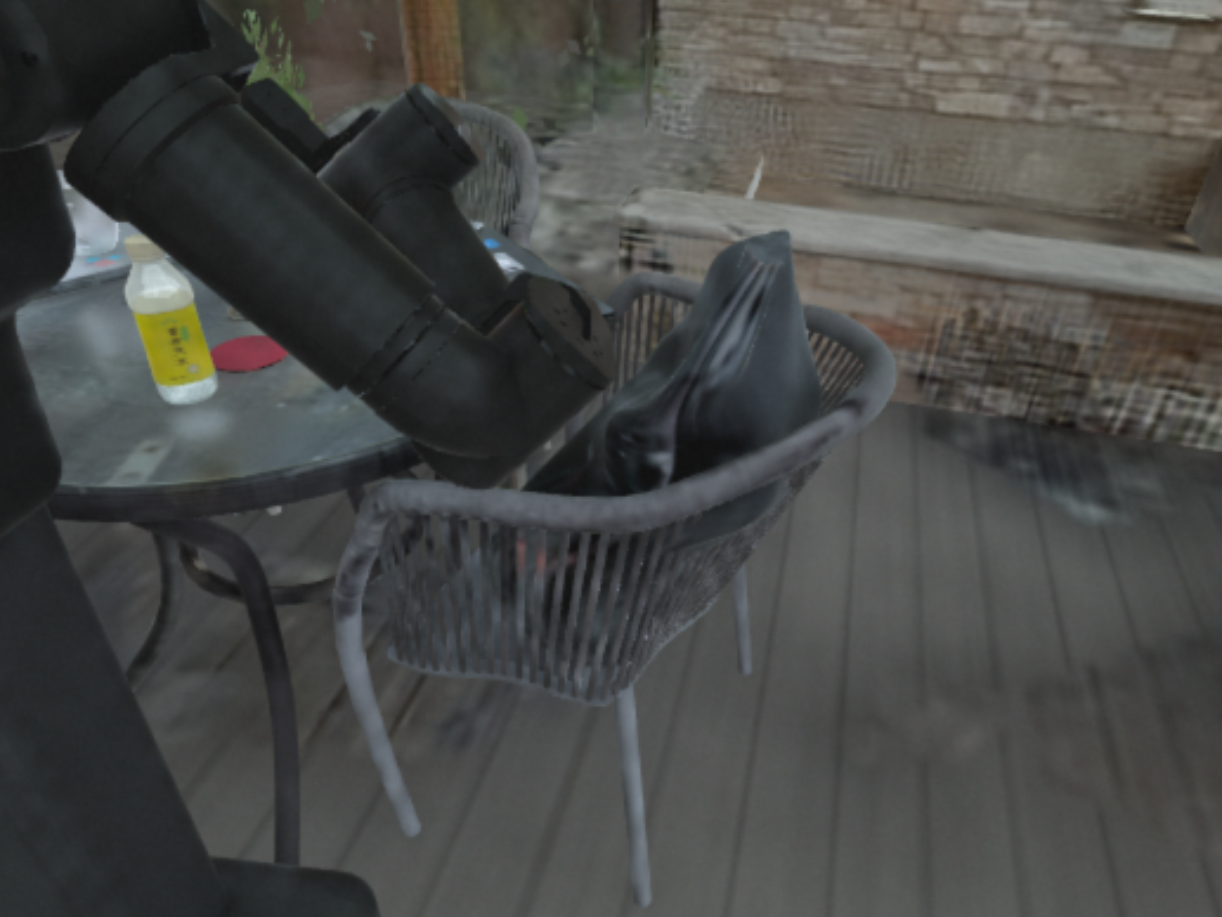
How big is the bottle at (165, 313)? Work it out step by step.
Real size ≈ 15.0 cm
Edges: (148, 262), (195, 404)
Size in pixels = sqrt((195 - 148)^2 + (404 - 262)^2) = 150 px
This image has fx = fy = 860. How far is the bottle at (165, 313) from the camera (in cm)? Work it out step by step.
Distance from the camera = focal length * real size / size in pixels = 860 * 15.0 / 150 = 86.0 cm
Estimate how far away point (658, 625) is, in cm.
97.6
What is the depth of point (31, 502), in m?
0.590
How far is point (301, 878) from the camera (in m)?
0.984
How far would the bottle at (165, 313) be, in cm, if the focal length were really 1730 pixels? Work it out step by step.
Distance from the camera = focal length * real size / size in pixels = 1730 * 15.0 / 150 = 173.0 cm
